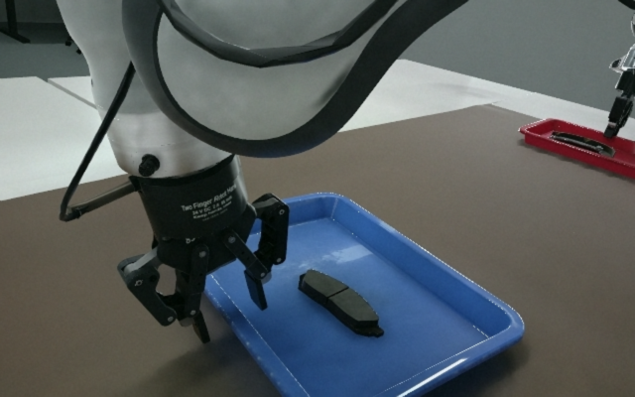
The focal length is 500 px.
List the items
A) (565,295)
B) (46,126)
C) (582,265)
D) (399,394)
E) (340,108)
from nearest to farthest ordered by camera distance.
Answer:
(340,108), (399,394), (565,295), (582,265), (46,126)

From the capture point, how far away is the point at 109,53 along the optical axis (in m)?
0.271

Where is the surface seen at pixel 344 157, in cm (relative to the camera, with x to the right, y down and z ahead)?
(5.3, -8.0, 96.3)

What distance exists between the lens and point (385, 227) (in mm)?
631

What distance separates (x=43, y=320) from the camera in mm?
455

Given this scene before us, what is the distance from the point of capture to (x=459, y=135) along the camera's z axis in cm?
123.0

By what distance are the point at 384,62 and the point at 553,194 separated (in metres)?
0.871

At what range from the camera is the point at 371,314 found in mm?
494

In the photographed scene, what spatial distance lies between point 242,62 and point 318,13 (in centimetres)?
4.7

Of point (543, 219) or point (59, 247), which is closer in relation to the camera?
point (59, 247)

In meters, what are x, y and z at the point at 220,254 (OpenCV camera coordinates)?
(-0.077, 0.045, 0.398)

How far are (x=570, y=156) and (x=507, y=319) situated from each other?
2.729 ft

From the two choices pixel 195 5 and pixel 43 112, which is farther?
pixel 43 112

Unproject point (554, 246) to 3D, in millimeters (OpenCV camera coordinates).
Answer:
(354, 72, 744)

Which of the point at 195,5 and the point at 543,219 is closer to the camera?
the point at 195,5

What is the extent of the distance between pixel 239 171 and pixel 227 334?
7.31 inches

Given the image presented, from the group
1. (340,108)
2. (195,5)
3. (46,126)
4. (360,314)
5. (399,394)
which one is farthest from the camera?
(46,126)

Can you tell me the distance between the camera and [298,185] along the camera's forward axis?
2.662 feet

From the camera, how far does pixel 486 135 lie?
1.267 metres

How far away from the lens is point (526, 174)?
1.033 metres

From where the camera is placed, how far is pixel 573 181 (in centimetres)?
103.6

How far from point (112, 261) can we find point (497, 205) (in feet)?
2.032

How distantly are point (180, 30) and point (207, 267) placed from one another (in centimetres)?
27.8
